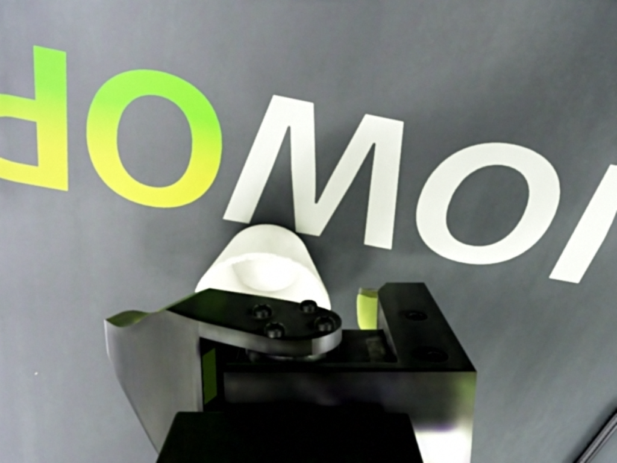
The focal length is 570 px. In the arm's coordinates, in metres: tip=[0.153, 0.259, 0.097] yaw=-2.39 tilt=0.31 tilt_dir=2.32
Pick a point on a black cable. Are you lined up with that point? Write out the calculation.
Black cable: at (596, 448)
Where the gripper would land: (305, 263)
Gap right in the picture: about 0.109 m
Gap up in the picture: about -0.085 m
Picture right, in the arm's axes = (cos(yaw), sin(yaw)) = (cos(-2.39), sin(-2.39)) = (-0.731, -0.683)
Picture up, in the arm's axes = (-sin(yaw), cos(yaw)) = (0.683, -0.731)
Move = gap right * picture right + gap up * picture up = 0.109 * (-0.731, -0.683) + (-0.085) * (0.683, -0.731) = (-0.138, -0.012) m
Target = tip + move = (0.153, 0.259) + (-0.138, -0.012) = (0.015, 0.247) m
Distance to move = sqrt((-0.138)^2 + (-0.012)^2) = 0.139 m
Lined up (within 0.02 m)? 0.139 >= 0.02, so no
